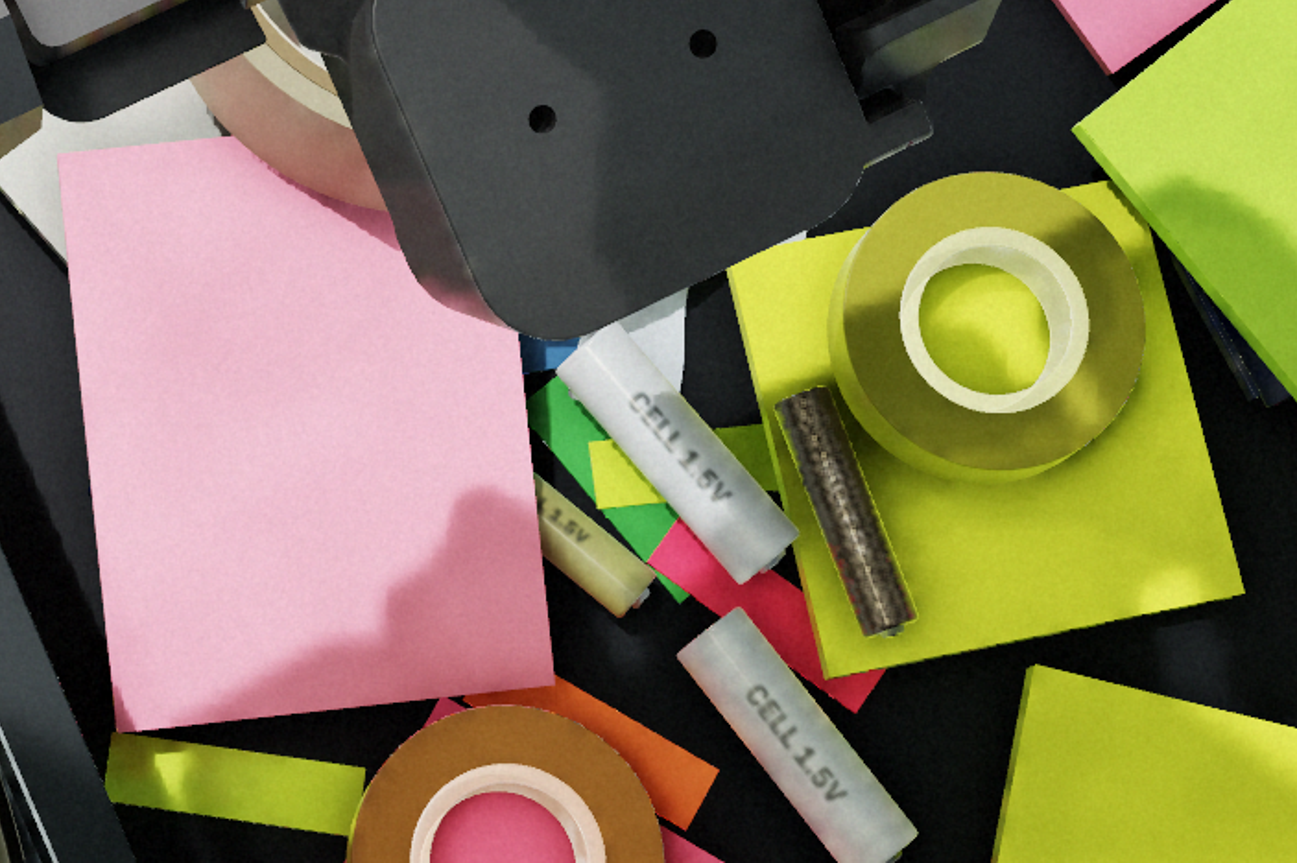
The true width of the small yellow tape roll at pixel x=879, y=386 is 5.5 cm.
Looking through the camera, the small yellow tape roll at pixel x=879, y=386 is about 72.8 cm away.
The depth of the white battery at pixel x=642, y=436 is 73.2 cm.
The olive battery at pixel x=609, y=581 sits 73.2 cm from the camera.
